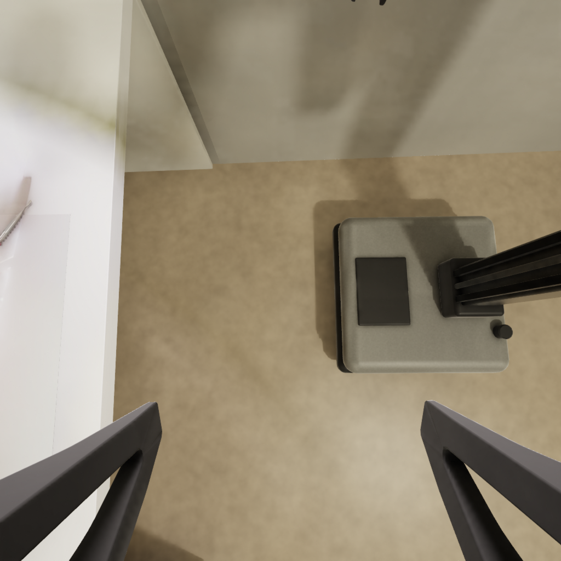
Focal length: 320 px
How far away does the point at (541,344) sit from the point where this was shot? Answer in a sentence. That's 1111 millimetres.
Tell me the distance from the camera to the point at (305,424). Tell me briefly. 1082 millimetres, roughly.
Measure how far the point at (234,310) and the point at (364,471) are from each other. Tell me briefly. approx 684 millimetres
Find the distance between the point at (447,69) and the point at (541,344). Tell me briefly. About 936 millimetres.
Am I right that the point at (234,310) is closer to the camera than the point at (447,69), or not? No
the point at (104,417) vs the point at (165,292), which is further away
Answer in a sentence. The point at (165,292), it's more distant.
